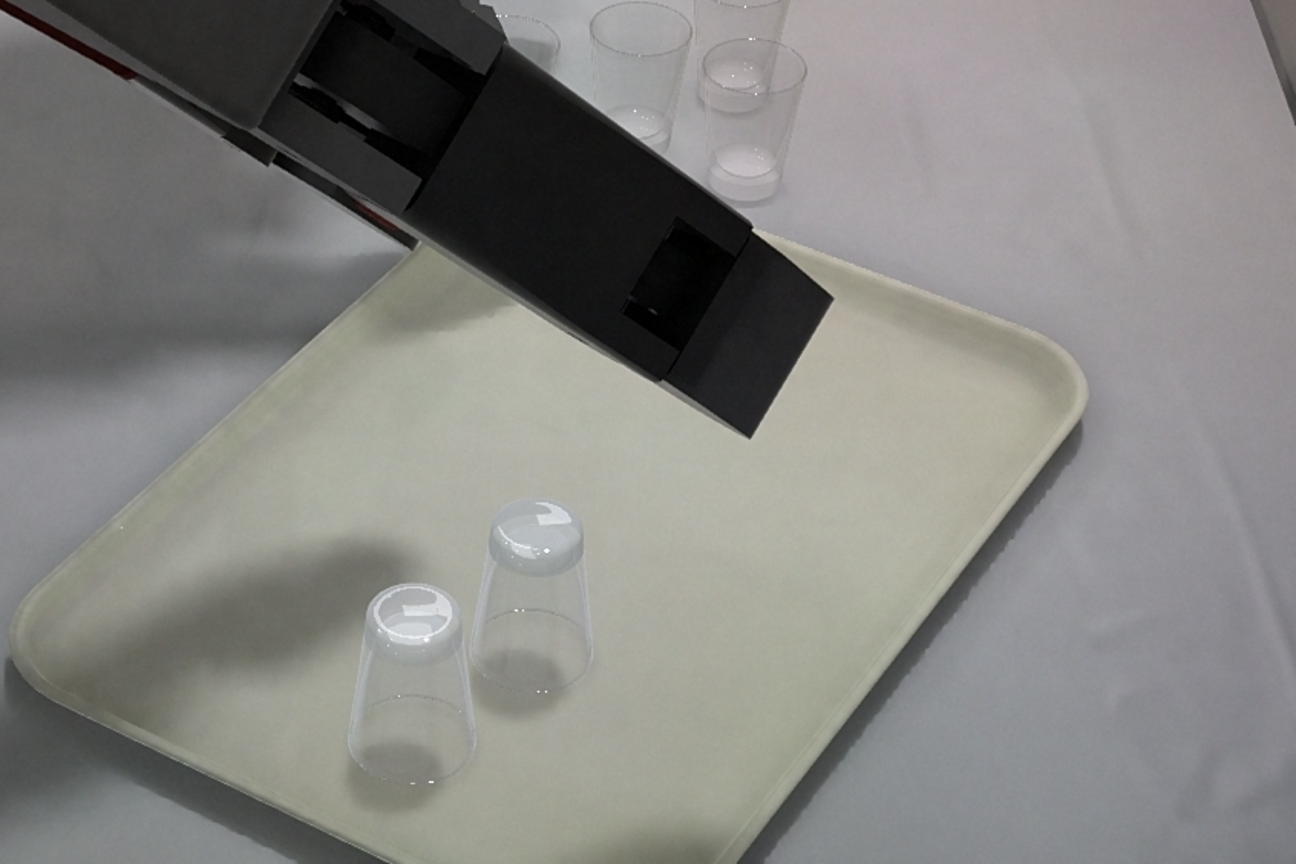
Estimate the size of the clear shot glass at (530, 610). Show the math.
Actual size ≈ 5.2 cm
Opposite edges: (530, 498), (530, 693)
Size in pixels = 693 - 498 = 195 px
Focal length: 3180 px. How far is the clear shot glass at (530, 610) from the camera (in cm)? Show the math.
Depth = focal length · actual size / size in pixels = 3180 · 5.2 / 195 = 84.8 cm
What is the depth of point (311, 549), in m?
0.88
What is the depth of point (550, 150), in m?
0.64
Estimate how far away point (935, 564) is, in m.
0.88
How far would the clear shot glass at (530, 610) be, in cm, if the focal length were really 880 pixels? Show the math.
Depth = focal length · actual size / size in pixels = 880 · 5.2 / 195 = 23.5 cm
